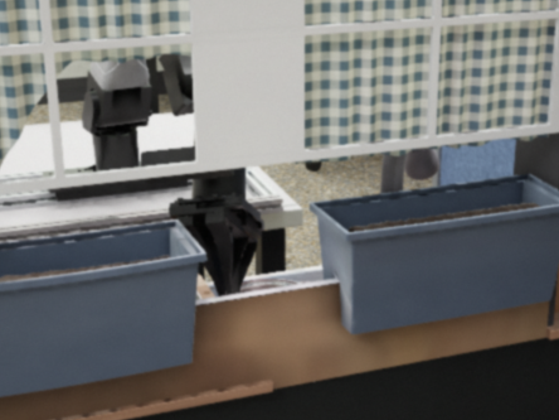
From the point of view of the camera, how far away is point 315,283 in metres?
1.016

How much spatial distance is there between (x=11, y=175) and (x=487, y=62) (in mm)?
750

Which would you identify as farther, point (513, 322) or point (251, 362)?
point (513, 322)

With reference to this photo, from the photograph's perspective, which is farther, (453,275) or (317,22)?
(453,275)

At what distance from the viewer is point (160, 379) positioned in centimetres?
98.8

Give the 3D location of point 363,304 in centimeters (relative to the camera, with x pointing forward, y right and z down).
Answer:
(99.9, 8.2, 9.2)

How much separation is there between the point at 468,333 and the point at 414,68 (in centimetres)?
29.7

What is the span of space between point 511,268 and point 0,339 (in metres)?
0.504

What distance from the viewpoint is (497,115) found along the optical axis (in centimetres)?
104.3

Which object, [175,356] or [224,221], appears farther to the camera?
[224,221]

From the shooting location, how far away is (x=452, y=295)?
1.032 metres

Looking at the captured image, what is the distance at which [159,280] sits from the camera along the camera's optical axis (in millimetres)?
912

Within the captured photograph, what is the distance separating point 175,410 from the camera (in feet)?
3.308

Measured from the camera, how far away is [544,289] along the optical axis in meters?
1.071

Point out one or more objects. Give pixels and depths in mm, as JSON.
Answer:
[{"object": "blue bin", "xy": [71, 313], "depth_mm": 897}, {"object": "blue-grey rectangular container", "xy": [441, 276], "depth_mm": 1017}]

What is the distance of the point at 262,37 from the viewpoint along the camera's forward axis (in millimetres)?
914

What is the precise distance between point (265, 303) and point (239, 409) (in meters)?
0.117

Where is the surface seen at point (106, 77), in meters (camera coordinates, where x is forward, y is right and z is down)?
(1.326, -0.222, -0.170)
